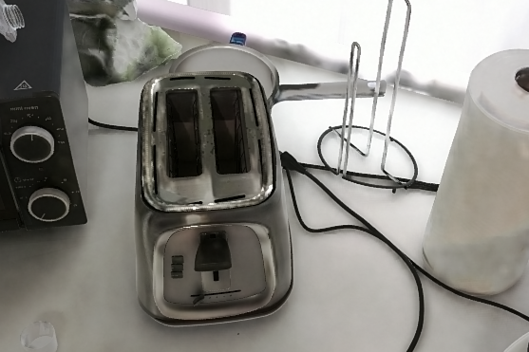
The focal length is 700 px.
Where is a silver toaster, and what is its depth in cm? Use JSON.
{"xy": [226, 255], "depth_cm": 68.9}
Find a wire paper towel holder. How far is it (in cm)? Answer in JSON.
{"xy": [394, 189], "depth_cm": 95.5}
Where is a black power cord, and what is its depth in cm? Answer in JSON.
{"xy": [287, 157], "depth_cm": 96.0}
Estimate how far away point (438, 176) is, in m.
0.994
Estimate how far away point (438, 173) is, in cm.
99.9
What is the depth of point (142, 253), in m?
0.708
